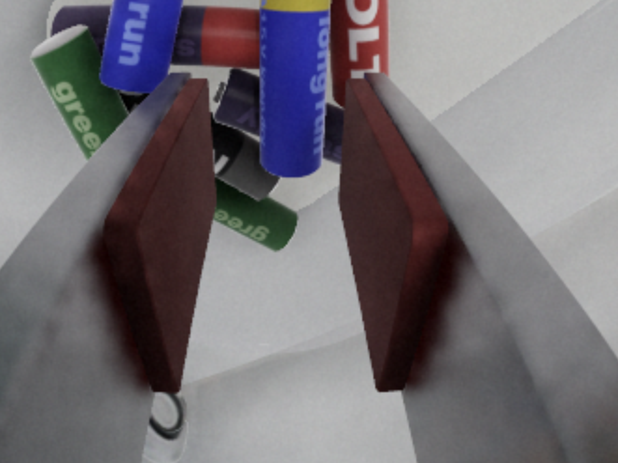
How far is the blue battery at (290, 94) from me, looking through this camera? Tell me briefly.

The depth is 85 millimetres.

distance camera pixel (391, 202)
Tell me briefly.

Around 43 millimetres.

Distance of pixel (221, 34) from the lens? Tell me briefly.

Roughly 86 millimetres from the viewpoint.

Let me know the depth of pixel (297, 142). Tell me briefly.

91 millimetres.

how far between pixel (221, 34) and the blue battery at (290, 94)
Tell me briefly.

20 millimetres

depth from camera for pixel (309, 90)
Tell me briefly.

Close to 85 millimetres.

Give me the range from the camera to pixel (342, 43). Tell me briefly.

Depth: 90 millimetres.

